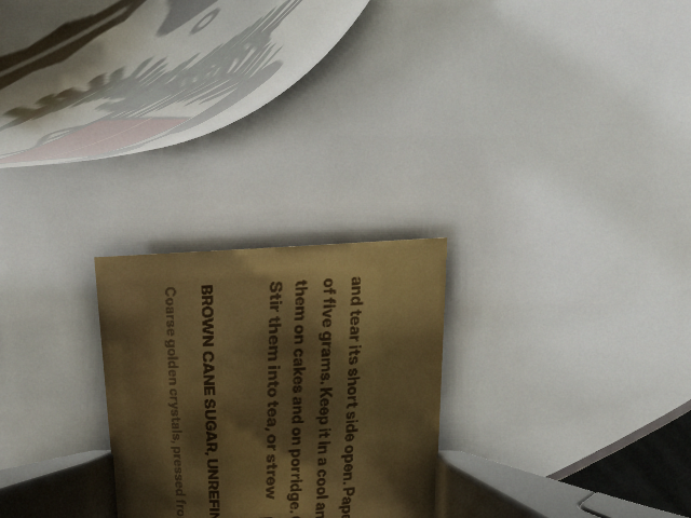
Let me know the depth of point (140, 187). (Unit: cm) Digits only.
11.3
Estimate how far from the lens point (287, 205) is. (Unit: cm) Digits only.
11.3
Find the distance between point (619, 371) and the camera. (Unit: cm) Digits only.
11.8
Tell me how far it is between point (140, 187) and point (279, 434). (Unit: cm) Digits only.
4.5
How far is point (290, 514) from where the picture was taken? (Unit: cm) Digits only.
10.5
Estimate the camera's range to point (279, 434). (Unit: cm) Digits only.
10.2
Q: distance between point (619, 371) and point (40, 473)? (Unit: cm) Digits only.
8.9
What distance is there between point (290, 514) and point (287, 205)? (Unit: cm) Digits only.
4.7
